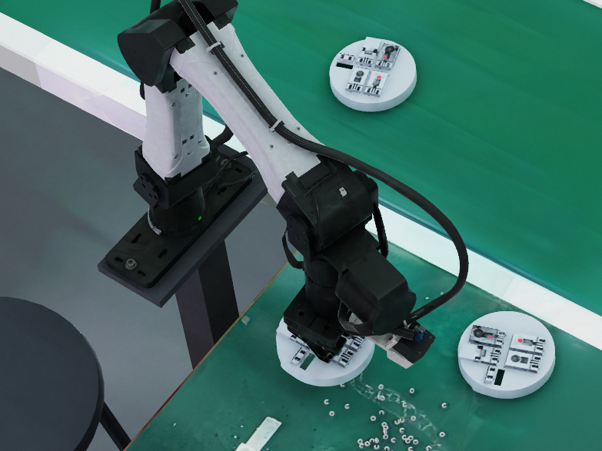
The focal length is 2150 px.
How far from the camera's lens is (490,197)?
98.31 inches

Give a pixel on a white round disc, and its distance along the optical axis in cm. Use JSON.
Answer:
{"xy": [362, 91], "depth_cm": 259.3}

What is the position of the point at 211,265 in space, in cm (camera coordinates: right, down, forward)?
(-10.7, 4.7, 255.2)

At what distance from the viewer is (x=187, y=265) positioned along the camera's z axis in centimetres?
246.9

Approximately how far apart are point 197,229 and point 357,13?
1.291 feet

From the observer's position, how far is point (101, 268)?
2480mm

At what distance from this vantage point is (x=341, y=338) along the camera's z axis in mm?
2221

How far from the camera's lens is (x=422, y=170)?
2530 mm

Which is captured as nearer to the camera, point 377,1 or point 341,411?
point 341,411

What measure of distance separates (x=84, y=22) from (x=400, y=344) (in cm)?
76.0

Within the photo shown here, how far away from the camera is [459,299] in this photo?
2407mm

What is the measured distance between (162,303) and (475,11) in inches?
22.25

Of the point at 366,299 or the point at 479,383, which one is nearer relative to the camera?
the point at 366,299

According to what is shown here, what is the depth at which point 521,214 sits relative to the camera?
247.8 cm

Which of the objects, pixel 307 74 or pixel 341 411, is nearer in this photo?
pixel 341 411

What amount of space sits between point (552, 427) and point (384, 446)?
18.1cm

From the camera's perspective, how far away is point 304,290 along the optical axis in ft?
7.288

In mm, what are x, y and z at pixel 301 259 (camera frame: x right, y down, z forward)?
(0, 39, 2461)
